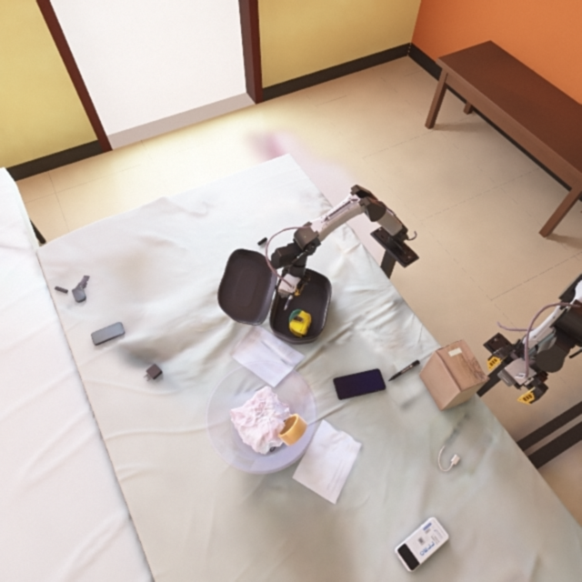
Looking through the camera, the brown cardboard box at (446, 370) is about 1.31 m away.
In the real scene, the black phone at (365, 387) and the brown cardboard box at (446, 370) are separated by 0.29 m, point to point.
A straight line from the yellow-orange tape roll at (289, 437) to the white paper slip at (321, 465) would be 0.16 m long.
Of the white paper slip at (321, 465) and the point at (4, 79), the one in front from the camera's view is the white paper slip at (321, 465).
